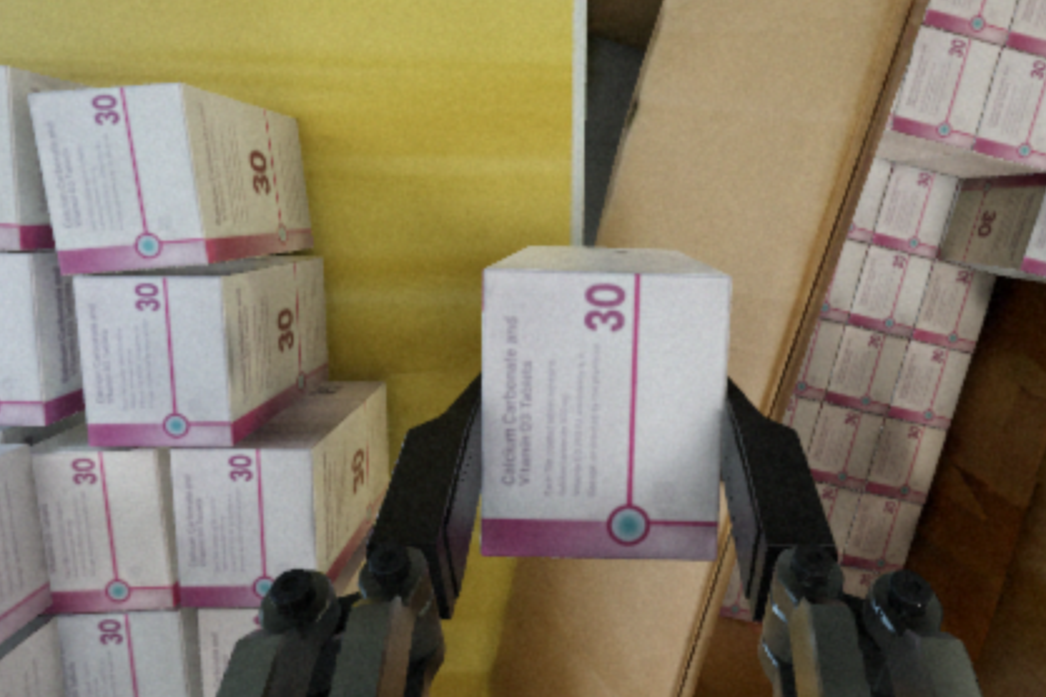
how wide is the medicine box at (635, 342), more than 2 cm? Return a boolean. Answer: true
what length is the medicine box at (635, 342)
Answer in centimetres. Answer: about 7.8 cm
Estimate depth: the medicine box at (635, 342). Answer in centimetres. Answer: about 13.8 cm
